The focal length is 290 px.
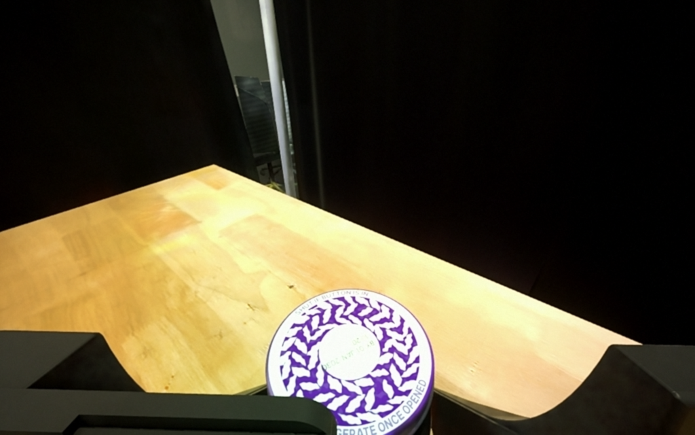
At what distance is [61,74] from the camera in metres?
0.48

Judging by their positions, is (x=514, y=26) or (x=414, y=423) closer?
(x=414, y=423)

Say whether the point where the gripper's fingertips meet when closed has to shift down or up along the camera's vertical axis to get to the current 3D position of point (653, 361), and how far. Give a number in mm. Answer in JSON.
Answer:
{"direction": "up", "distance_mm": 65}

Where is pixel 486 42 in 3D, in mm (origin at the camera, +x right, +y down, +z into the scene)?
(200, -251, 411)

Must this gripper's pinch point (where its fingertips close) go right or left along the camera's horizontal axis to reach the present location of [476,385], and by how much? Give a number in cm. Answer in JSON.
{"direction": "right", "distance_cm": 10.2}

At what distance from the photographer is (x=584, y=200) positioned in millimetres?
487

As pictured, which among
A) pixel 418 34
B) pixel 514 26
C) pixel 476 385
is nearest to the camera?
pixel 476 385

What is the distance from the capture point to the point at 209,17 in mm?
667

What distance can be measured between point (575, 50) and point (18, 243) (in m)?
0.81

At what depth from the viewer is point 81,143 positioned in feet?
1.72

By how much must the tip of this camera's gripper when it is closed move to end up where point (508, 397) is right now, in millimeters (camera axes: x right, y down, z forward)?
(122, 53, 80)

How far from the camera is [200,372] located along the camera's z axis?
0.25 meters

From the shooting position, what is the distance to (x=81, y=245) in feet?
1.35

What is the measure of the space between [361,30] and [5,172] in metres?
0.66

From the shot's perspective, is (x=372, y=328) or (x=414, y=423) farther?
(x=372, y=328)

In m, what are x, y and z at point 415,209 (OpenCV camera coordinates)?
(0.155, -0.020, 0.660)

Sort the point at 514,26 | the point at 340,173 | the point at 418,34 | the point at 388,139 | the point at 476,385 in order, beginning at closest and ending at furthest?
the point at 476,385 < the point at 514,26 < the point at 418,34 < the point at 388,139 < the point at 340,173

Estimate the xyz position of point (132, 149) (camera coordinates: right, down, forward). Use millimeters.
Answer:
(-439, -138, 586)

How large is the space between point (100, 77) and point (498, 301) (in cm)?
72.4

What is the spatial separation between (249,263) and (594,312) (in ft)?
2.02

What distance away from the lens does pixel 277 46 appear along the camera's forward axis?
2.736 feet

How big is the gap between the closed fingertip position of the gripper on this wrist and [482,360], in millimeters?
161

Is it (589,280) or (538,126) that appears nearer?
(538,126)

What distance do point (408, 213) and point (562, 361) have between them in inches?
17.90

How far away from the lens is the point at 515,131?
449 millimetres

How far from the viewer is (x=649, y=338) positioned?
1.587 feet

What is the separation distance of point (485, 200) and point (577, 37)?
0.848ft
